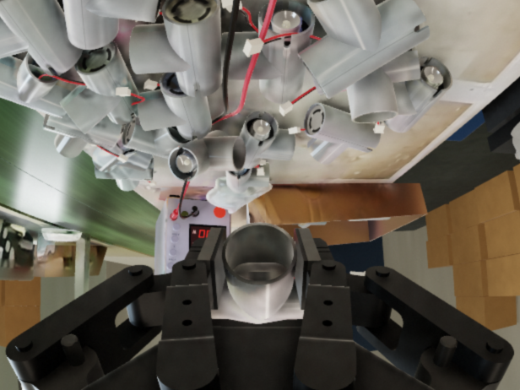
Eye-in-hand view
How distant is the grey housing located at (x=351, y=15) from the gripper fingertips (inches)? Return JSON.
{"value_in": 4.9}
